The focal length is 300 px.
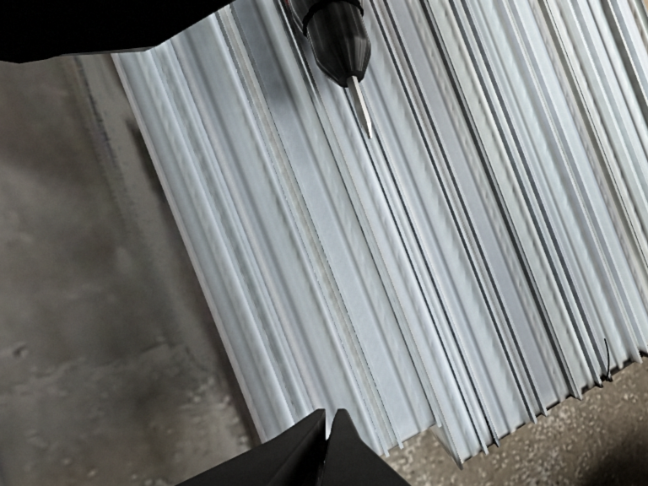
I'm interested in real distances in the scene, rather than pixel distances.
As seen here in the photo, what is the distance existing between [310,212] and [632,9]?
0.30 meters

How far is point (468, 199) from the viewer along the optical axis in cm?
18.1

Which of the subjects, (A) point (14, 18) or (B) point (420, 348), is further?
(B) point (420, 348)

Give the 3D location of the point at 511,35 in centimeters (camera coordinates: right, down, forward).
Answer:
(13.0, -14.3, 19.2)

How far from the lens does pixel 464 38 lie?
0.19 metres

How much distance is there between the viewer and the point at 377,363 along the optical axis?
0.17 metres

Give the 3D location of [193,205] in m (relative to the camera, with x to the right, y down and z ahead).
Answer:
(-0.066, -0.019, 0.169)

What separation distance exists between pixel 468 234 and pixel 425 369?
0.09 meters

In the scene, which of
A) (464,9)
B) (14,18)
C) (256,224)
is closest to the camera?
(14,18)

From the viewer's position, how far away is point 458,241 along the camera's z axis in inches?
7.04

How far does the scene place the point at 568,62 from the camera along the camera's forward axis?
0.629 feet

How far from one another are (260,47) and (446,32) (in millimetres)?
119

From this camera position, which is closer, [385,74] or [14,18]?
[14,18]

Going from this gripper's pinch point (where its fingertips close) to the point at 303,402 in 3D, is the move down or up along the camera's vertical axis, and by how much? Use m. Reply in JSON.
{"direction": "down", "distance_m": 0.023}

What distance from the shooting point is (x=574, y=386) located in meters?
0.17

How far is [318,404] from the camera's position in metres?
0.17

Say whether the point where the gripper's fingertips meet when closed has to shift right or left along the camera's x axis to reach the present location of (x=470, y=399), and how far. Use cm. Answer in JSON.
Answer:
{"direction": "right", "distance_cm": 8.5}

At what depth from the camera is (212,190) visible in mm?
170

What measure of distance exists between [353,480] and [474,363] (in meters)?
0.16

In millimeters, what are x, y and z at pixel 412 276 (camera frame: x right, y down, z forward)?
(53, 20, 175)

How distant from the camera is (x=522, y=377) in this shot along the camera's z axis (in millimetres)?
175

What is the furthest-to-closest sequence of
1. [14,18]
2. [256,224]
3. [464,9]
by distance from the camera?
[464,9], [256,224], [14,18]

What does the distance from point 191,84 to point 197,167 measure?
0.153 feet

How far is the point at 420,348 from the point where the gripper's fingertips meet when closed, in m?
0.09

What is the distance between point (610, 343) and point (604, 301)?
29 mm

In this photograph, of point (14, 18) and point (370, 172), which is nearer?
point (14, 18)

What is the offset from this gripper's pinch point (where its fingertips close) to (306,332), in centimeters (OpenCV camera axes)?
(-1.1, -1.4, 6.5)
